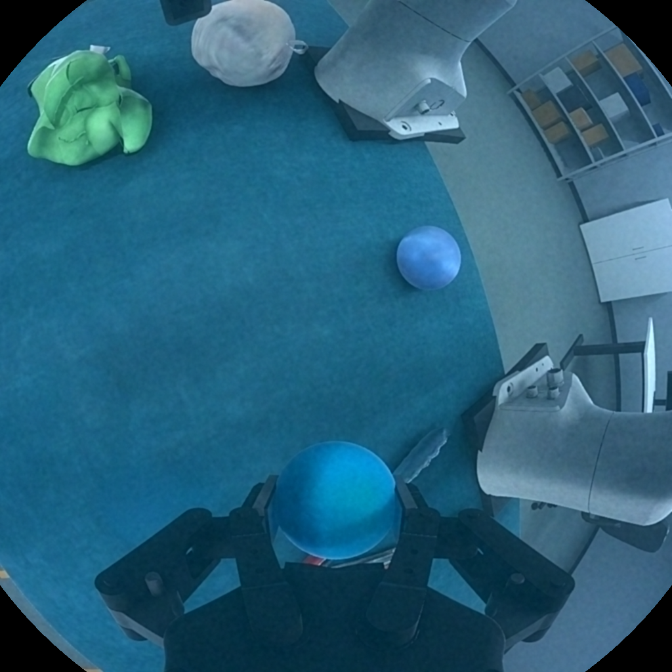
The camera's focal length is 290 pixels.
<question>What's the length of the vector from the blue ball at pixel (x=339, y=520) to pixel (x=443, y=445)?</question>
<answer>225 mm</answer>
<question>Where along the depth axis is pixel (x=436, y=218), counting from the camera?</question>
<answer>306 mm</answer>
<question>Please identify which of the blue ball at pixel (x=339, y=520) and pixel (x=123, y=554) is nearest the camera.</question>
<answer>the blue ball at pixel (x=339, y=520)</answer>
<question>Compute the depth of pixel (x=67, y=186) in camera coordinates.</question>
<answer>154 mm</answer>
<question>Say the depth of pixel (x=386, y=391).</question>
<answer>262 mm</answer>
<question>Tell me if pixel (x=443, y=445) is farther away than pixel (x=76, y=346). Reply YES or NO.</question>
<answer>YES</answer>
<question>Find the distance between pixel (x=449, y=344) and the camera.</question>
<answer>298 mm</answer>
